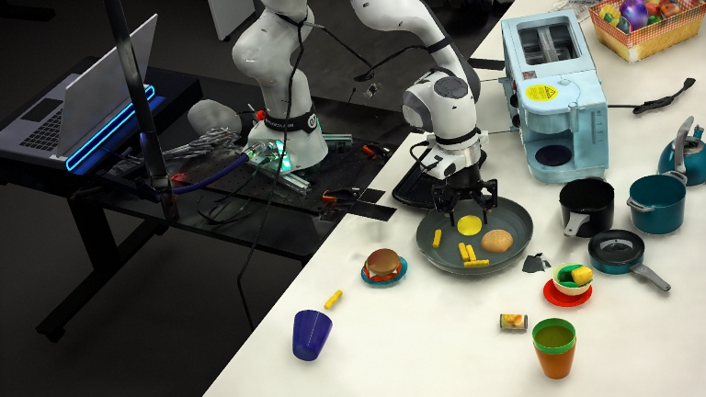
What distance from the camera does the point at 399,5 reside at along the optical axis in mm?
2290

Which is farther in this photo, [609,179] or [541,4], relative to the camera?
[541,4]

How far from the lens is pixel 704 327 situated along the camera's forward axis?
2123 millimetres

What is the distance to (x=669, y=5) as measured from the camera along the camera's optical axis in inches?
113.85

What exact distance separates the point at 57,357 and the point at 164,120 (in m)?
0.905

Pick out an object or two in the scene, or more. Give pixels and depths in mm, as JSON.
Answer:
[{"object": "black pot", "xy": [591, 219], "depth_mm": 2340}, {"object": "teal pot", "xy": [666, 193], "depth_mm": 2406}, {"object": "yellow basket", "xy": [695, 10], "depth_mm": 2890}]

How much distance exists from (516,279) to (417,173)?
0.446 metres

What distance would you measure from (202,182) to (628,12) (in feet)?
3.861

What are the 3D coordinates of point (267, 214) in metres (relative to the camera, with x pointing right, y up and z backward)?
(-0.207, -0.039, -2.712)

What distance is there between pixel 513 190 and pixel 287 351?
2.184 ft

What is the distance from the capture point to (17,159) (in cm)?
295.2

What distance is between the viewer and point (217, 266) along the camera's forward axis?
3.719 m

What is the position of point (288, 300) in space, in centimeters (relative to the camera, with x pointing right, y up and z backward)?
(-13.7, -21.5, -238.3)

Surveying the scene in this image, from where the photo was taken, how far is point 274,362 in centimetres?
223.8

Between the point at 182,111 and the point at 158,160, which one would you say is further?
the point at 182,111

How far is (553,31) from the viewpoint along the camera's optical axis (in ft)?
9.167

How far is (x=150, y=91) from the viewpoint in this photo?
10.218 feet

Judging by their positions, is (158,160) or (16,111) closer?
(158,160)
